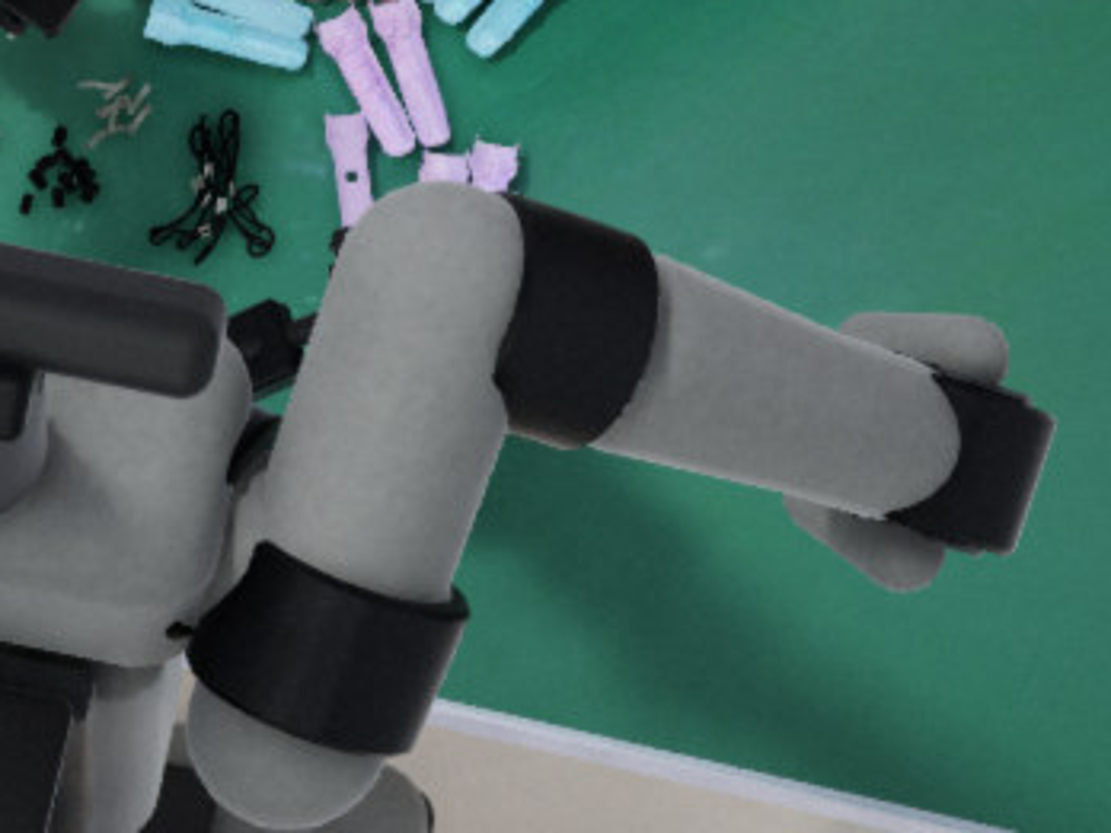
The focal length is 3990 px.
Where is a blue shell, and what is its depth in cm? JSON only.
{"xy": [234, 39], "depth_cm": 219.4}
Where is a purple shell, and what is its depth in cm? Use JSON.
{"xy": [346, 135], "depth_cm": 218.1}
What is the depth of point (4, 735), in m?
1.545
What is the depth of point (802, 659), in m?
2.099
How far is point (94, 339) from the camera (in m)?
1.356
